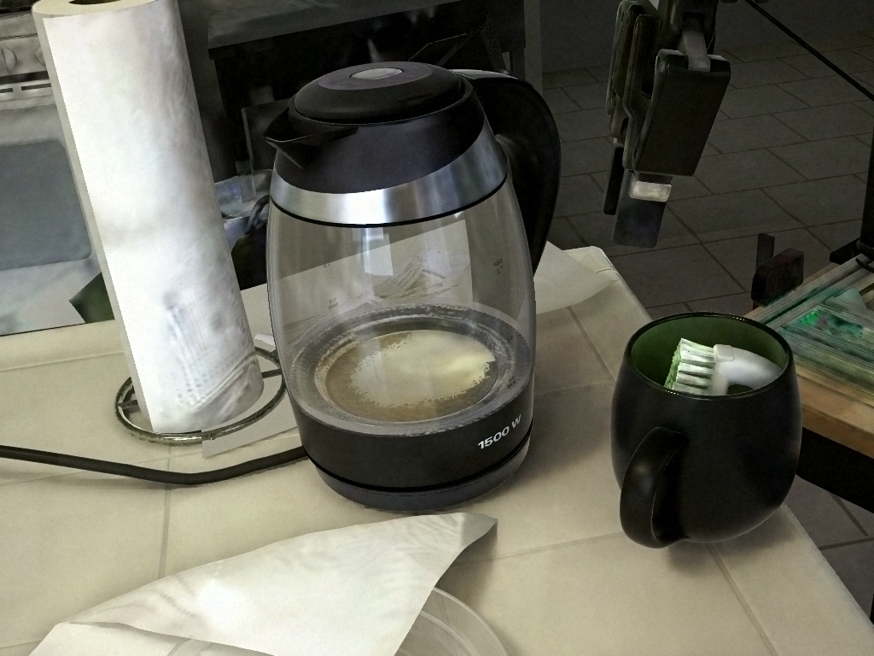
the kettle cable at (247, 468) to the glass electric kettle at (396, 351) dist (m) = 0.170
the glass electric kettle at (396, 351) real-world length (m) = 0.244
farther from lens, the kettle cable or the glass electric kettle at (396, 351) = kettle cable
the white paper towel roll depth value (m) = 0.674
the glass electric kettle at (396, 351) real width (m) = 0.153
